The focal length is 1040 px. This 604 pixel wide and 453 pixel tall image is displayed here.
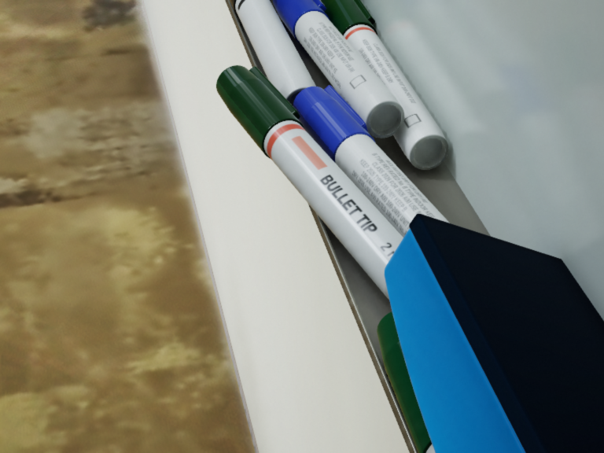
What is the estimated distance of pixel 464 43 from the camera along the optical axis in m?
0.357

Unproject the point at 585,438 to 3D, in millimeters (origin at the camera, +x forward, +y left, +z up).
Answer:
(225, -62, -46)

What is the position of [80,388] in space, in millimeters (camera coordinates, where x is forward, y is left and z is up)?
(1450, 305, -223)

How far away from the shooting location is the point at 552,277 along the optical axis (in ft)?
0.947

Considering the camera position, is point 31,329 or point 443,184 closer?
point 443,184

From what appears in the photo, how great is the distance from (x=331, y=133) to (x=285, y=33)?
0.087 m

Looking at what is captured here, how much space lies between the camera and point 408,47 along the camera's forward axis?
0.421 metres

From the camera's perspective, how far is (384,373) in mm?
299

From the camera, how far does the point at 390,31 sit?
17.47 inches

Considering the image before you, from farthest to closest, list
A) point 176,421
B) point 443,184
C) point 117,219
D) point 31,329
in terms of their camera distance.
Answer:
point 117,219
point 31,329
point 176,421
point 443,184

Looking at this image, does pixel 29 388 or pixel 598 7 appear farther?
pixel 29 388

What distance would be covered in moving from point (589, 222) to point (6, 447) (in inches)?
47.68

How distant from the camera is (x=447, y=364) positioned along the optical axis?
0.822 ft

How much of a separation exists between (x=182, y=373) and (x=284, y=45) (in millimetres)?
1079

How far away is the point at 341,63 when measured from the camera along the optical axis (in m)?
0.416

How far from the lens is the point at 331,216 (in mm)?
345

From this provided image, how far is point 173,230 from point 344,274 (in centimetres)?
142.1
